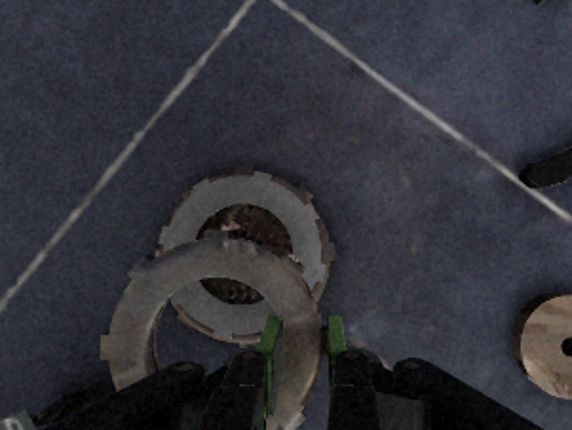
Question: Could you estimate how far the single grey clutch ring at (308,233) is from the camera in cm?
Answer: 19.0

Question: camera to the spot at (249,406) distance pls
(Unit: cm)
Answer: 7.6

Question: What depth would a depth sensor at the camera report for the clutch plate at (168,269) in cm?
Answer: 14.7

Question: how far is the clutch plate at (168,269) from the small brown metal disc at (569,311) in real life
(Unit: cm)
Answer: 23.7

Question: Work out how far the small brown metal disc at (569,311) is from the camera's viewpoint. (Unit: cm)
Answer: 16.9

Question: What's the depth of the spot at (464,71) in this frame in cm?
Answer: 17.9

